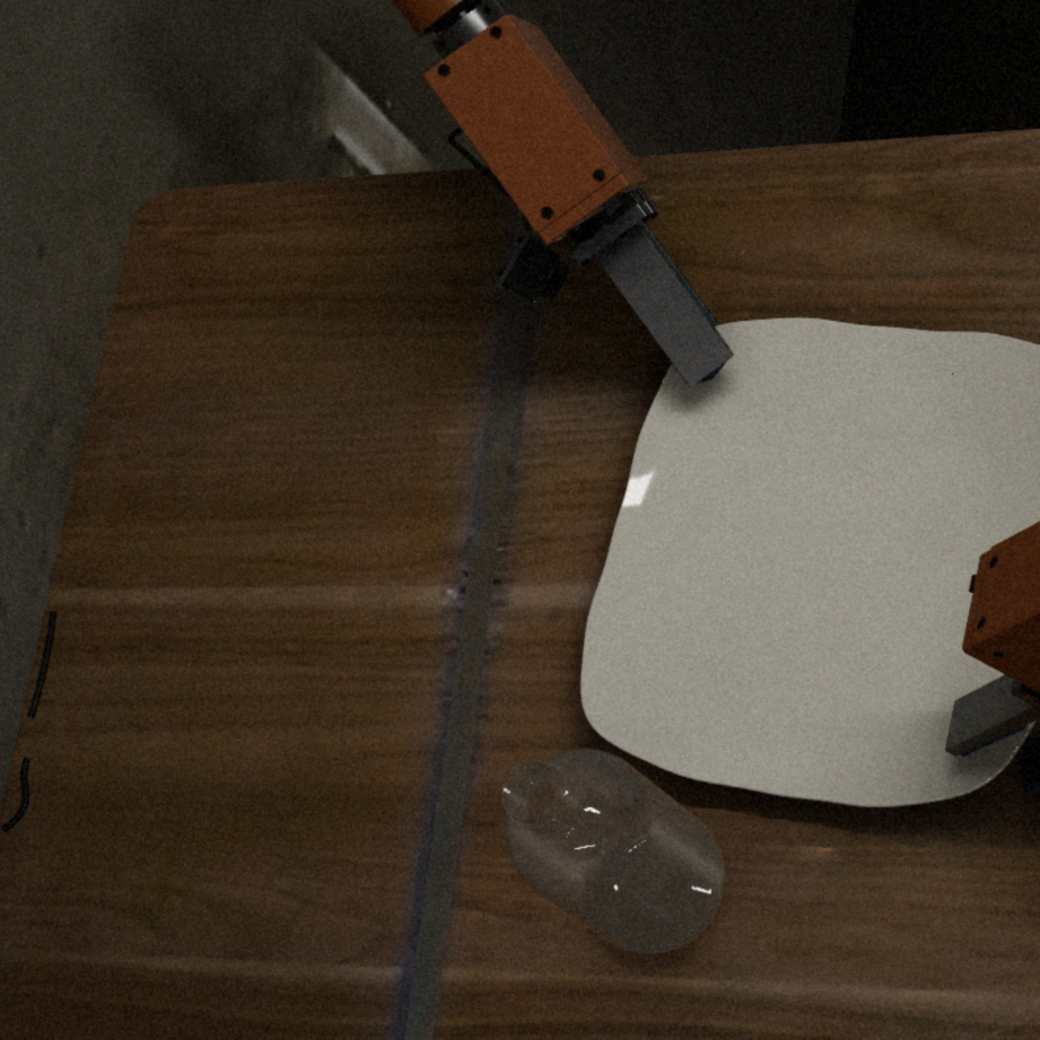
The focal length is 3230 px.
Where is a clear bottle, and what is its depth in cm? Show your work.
Pixel: (554, 813)
Edge pixels: (560, 909), (658, 786)
Span in pixels = √((658 − 560)² + (909 − 786)²) = 157 px
Actual span ≈ 6.2 cm
Depth = focal length × actual span / span in pixels = 3230 × 6.2 / 157 = 127.6 cm
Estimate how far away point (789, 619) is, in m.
1.372
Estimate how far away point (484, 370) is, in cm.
149.9
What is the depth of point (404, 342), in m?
1.523
